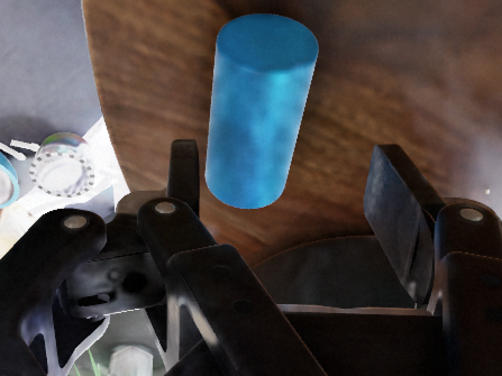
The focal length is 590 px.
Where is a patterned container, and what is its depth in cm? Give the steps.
Pixel: (67, 152)
Endpoints: (31, 164), (94, 164)
Size in the image = 94 - 31 = 63 px
Actual size ≈ 12.4 cm
Depth = focal length × actual size / size in the image = 590 × 12.4 / 63 = 116.1 cm
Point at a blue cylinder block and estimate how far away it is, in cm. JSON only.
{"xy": [264, 76], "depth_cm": 16.1}
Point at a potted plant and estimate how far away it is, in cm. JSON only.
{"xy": [135, 363], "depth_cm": 141.9}
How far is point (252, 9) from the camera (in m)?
0.18
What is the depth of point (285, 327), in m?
0.09
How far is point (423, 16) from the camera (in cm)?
17.7
